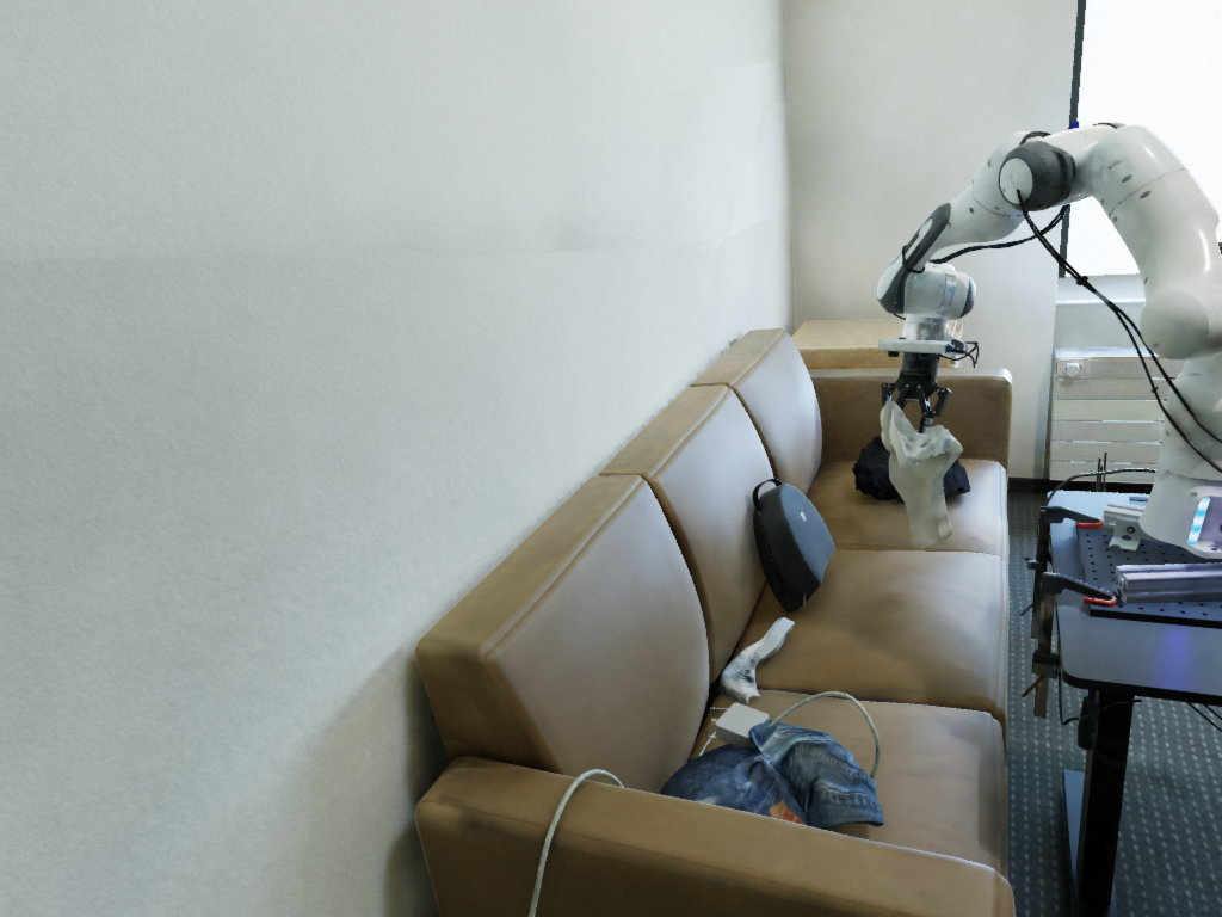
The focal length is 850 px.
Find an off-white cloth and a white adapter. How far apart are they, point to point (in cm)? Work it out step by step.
Off-white cloth: at (924, 473), depth ≈ 182.7 cm
White adapter: at (729, 728), depth ≈ 139.9 cm
Gap across the image ≈ 63.0 cm
Depth gap = 182.7 - 139.9 = 42.8 cm
Straight-line distance = √(gap across the image² + depth gap²) = √(63.0² + 42.8²) = 76.2 cm
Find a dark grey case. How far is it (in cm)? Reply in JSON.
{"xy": [790, 539], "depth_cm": 183.7}
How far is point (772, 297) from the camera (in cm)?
297.8
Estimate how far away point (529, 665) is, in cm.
116.1
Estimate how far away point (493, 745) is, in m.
1.167
